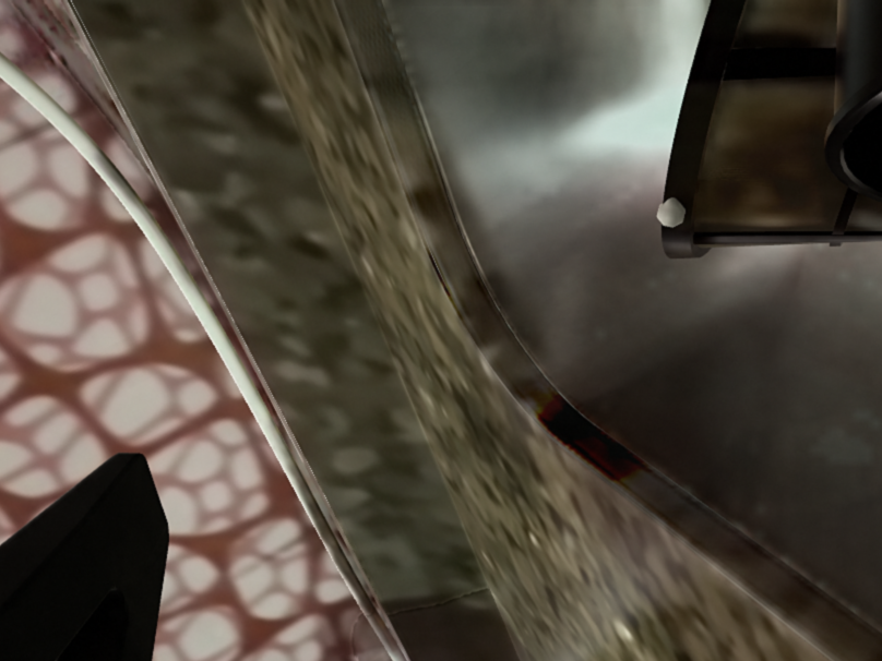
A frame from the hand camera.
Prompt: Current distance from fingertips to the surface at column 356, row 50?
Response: 21.7 cm.

